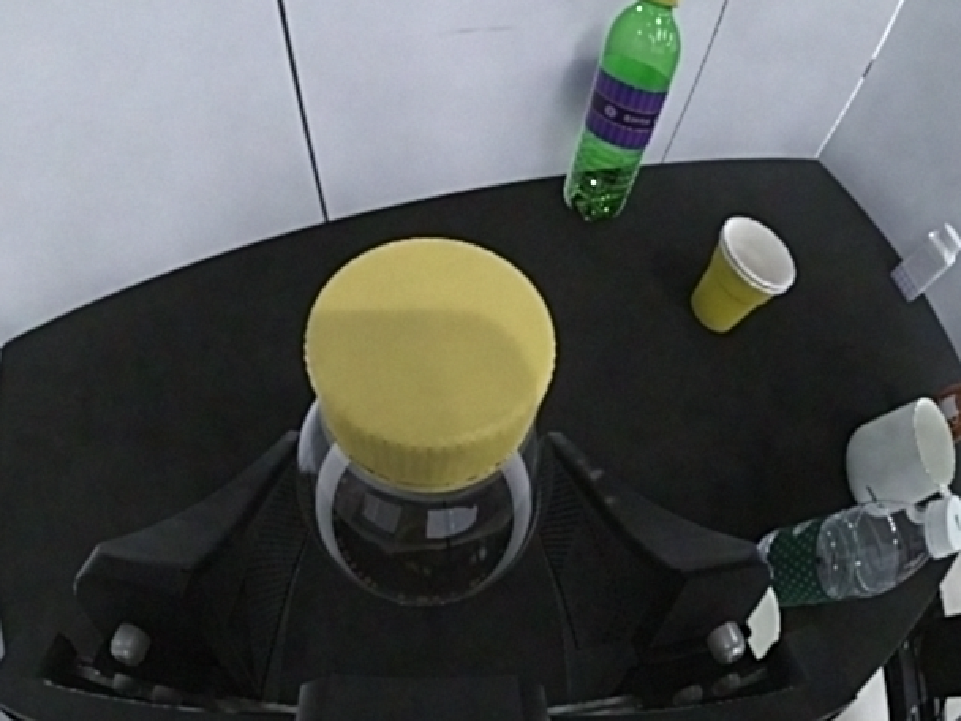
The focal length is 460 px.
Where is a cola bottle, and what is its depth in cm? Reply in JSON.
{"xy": [362, 533], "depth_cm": 7.5}
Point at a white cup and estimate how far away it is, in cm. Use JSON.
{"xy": [914, 471], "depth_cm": 20.7}
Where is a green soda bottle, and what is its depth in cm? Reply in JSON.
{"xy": [610, 154], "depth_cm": 33.5}
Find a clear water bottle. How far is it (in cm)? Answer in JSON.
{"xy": [860, 536], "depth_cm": 15.9}
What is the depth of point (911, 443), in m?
0.213
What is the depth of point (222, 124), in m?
0.290
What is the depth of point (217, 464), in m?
0.311
